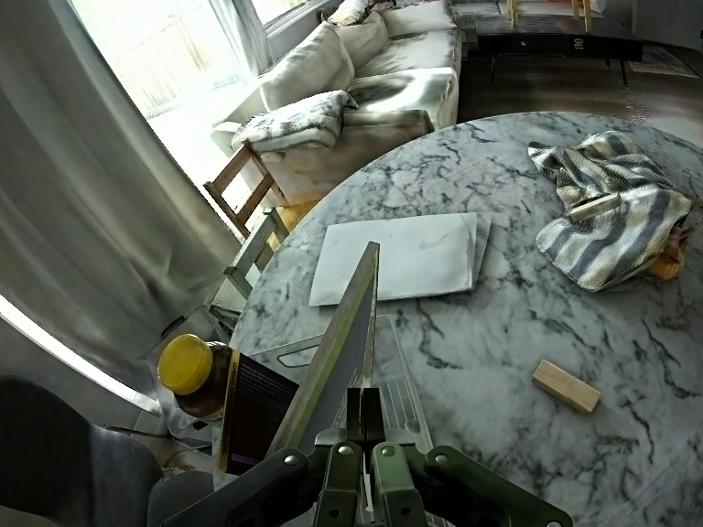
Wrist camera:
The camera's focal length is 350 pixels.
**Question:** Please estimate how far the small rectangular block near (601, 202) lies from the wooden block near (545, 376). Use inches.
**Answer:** 9.6 inches

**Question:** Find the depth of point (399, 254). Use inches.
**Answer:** 18.8 inches

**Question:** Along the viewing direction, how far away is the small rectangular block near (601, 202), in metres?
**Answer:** 0.378 metres

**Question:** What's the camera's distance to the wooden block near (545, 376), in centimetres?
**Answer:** 31.6 centimetres

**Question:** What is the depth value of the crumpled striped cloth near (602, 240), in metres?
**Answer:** 0.369 metres

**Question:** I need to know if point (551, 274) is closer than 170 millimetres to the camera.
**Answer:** no

